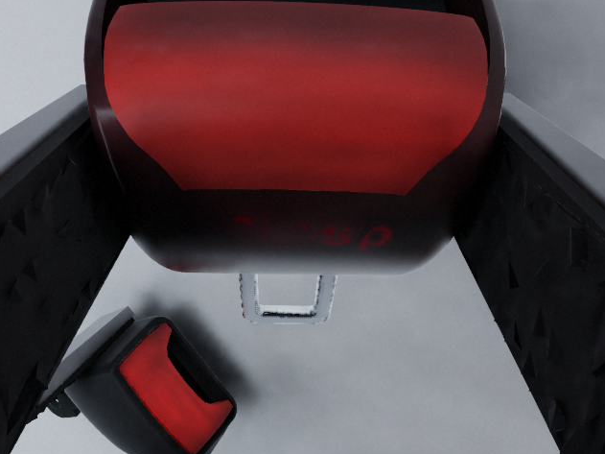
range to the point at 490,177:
77 mm
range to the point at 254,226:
75 mm
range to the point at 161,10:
68 mm
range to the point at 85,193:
73 mm
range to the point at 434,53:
68 mm
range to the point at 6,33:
196 mm
